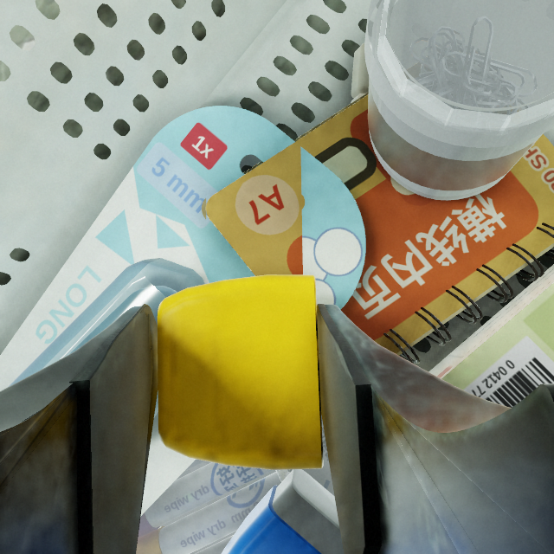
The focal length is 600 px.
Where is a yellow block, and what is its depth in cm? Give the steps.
Position in the image: (267, 416)
Endpoints: (236, 278), (241, 466)
Size in pixels = sqrt((241 - 236)^2 + (466 - 278)^2) = 188 px
Actual size: about 4.3 cm
Depth = focal length * actual size / size in pixels = 600 * 4.3 / 188 = 13.7 cm
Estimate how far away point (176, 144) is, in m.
0.19
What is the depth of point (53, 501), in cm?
8.1
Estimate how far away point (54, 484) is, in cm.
8.2
